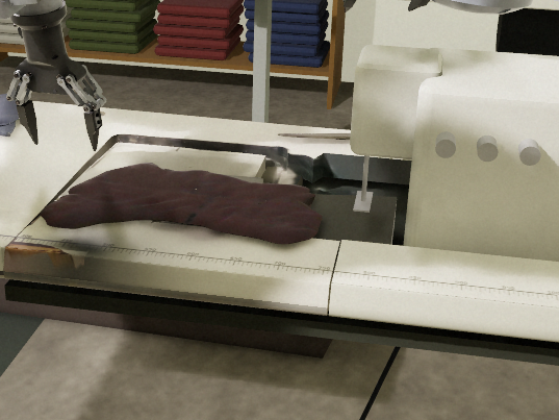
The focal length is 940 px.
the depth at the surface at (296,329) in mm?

1053

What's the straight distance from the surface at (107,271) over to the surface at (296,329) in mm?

221

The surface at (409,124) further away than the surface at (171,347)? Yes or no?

No

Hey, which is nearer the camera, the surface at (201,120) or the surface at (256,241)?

surface at (256,241)

